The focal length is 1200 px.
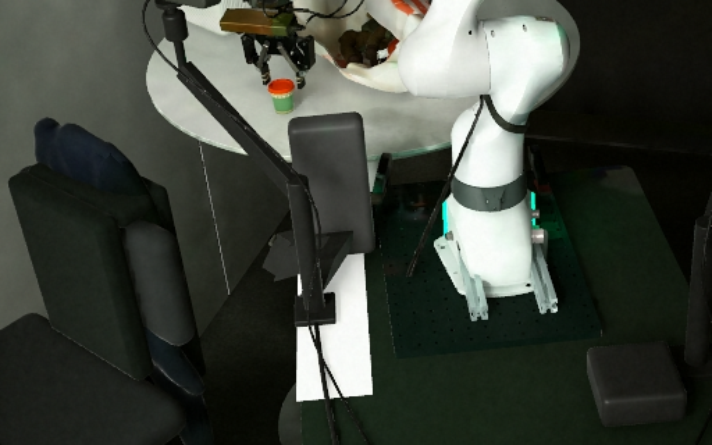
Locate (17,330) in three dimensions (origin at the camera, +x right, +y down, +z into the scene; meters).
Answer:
(-0.616, 0.196, 2.176)

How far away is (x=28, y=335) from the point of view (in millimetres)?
2159

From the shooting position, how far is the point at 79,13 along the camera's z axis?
8.929ft

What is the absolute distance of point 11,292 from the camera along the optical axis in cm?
260.4

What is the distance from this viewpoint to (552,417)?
1.62 metres

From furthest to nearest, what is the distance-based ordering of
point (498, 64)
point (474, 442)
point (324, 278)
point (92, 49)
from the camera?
1. point (92, 49)
2. point (324, 278)
3. point (498, 64)
4. point (474, 442)

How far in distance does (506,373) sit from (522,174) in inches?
13.13

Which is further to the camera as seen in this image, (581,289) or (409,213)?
(409,213)

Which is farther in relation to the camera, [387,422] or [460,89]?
[460,89]

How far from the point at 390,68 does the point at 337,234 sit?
44.9 centimetres

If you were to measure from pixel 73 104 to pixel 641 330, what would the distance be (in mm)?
1512

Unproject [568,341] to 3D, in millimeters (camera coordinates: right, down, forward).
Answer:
(311, 174, 1752)

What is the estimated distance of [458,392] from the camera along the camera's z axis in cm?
168.2

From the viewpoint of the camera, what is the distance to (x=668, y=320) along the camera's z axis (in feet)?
5.81

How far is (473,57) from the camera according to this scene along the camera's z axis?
1.73 metres

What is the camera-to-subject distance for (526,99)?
1769mm

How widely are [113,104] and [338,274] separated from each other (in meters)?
1.17
